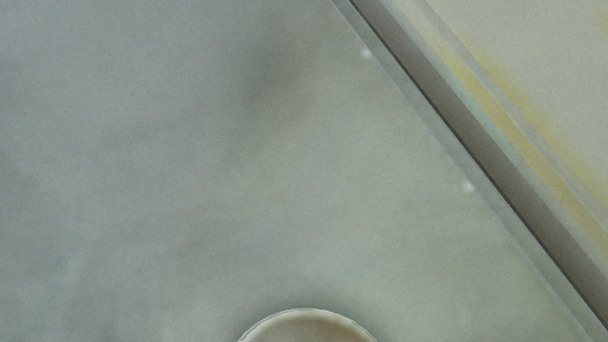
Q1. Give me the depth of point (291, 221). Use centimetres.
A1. Point (291, 221) has a depth from the camera of 19.4 centimetres.

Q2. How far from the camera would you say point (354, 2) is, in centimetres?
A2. From where the picture was taken, point (354, 2) is about 26.1 centimetres away.

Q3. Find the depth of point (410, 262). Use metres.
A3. Measured from the camera, point (410, 262) is 0.191 metres away.

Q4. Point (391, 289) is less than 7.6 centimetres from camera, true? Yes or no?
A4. No.

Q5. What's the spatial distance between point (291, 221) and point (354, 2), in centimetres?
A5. The 3D distance between point (291, 221) and point (354, 2) comes to 9.3 centimetres.

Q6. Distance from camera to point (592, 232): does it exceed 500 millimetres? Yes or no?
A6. No.

